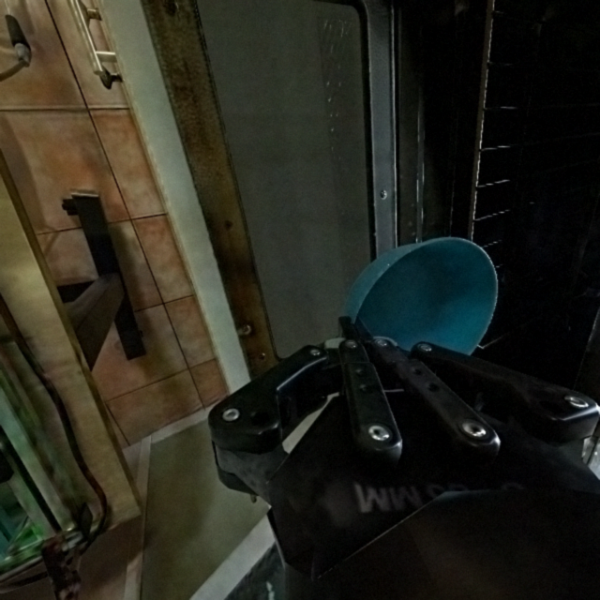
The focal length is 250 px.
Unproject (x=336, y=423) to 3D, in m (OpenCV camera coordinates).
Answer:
(0.011, 0.039, 0.079)

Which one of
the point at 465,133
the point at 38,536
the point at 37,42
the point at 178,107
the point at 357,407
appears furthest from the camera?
the point at 37,42

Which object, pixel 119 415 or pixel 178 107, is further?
pixel 119 415

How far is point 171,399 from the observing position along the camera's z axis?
1245mm

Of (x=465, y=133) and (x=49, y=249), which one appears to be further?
(x=49, y=249)

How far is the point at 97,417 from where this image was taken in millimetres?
406

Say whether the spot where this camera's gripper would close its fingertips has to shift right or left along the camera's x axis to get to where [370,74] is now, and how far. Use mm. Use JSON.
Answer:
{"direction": "right", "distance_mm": 30}

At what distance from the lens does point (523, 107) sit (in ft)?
0.679

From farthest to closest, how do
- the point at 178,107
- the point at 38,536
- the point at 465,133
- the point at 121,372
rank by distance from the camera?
the point at 121,372 → the point at 38,536 → the point at 465,133 → the point at 178,107

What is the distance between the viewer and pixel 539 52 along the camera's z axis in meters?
0.311

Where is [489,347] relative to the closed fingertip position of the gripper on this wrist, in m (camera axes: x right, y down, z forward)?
(0.167, 0.029, 0.096)

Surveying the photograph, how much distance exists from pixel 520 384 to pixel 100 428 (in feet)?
1.794

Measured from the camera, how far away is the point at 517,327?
0.284m

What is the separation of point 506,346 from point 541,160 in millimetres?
294

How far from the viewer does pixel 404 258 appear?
18.9 cm

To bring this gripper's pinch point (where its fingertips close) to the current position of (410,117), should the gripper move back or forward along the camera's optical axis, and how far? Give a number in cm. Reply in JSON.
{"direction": "forward", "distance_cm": 7.9}

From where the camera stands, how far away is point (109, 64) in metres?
0.840

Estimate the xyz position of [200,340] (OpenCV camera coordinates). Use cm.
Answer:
(-48.6, 19.9, 123.1)

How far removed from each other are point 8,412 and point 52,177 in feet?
2.955

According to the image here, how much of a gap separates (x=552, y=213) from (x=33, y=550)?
2.992 ft

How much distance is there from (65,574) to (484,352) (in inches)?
25.94

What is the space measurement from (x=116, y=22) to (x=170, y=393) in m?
1.332

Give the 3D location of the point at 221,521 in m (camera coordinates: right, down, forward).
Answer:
(-0.267, 0.757, 0.863)

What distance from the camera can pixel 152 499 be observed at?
0.970m

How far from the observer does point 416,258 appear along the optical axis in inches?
7.52

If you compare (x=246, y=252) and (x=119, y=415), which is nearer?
(x=246, y=252)

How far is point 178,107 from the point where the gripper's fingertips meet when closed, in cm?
18.7
